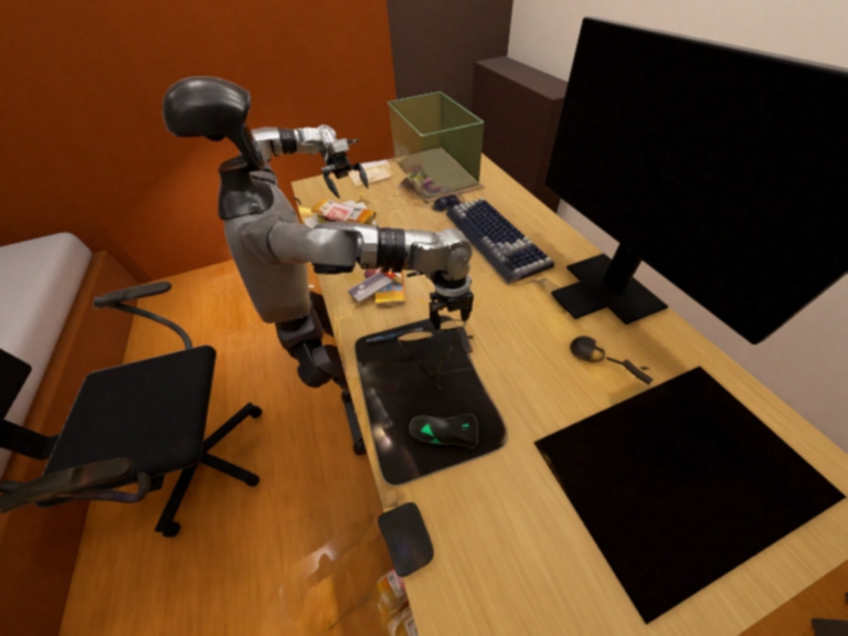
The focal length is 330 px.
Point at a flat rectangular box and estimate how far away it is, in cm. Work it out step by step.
Pixel: (366, 288)
Edges: (352, 297), (386, 276)
Size in pixels = √((386 - 352)² + (297 - 276)²) = 40 px
Actual size ≈ 11.0 cm
Distance = focal length × actual size / size in pixels = 330 × 11.0 / 40 = 90.8 cm
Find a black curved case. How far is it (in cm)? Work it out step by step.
Pixel: (425, 430)
Edges: (409, 431), (478, 431)
Size in pixels = 478 - 409 = 69 px
Actual size ≈ 13.0 cm
Distance = focal length × actual size / size in pixels = 330 × 13.0 / 69 = 62.2 cm
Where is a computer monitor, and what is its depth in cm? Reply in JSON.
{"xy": [666, 144], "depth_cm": 59.6}
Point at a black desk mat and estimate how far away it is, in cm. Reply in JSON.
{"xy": [663, 517], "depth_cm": 54.3}
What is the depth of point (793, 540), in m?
0.517
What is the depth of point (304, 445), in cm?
143.5
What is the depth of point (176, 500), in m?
1.233
